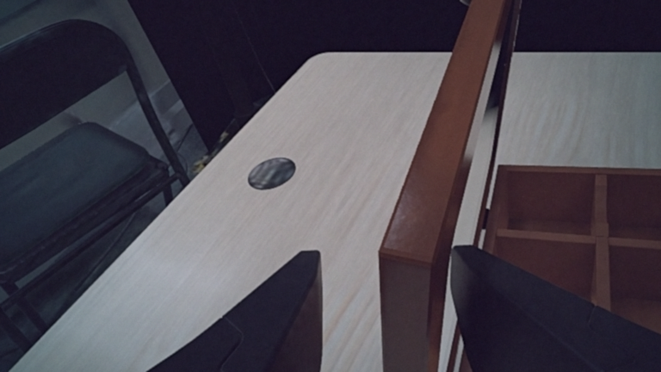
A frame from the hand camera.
How far away does pixel (287, 344) sit from the point where this was shot, in cm? Reply in plain English.

Its depth is about 6.9 cm.

For the folding chair at (45, 222) and pixel (410, 300), whose distance to the camera is larger? Reply in plain English.

The folding chair at (45, 222) is farther.

How far does the camera sit from pixel (56, 36), in cm? Reply in plain English.

It's 84.1 cm away.

Has pixel (213, 253) got more than 20 cm of space between it and the camera? (Y/N)

Y.

In this image, is pixel (500, 348) over 4 cm away from the camera? (Y/N)

Y.

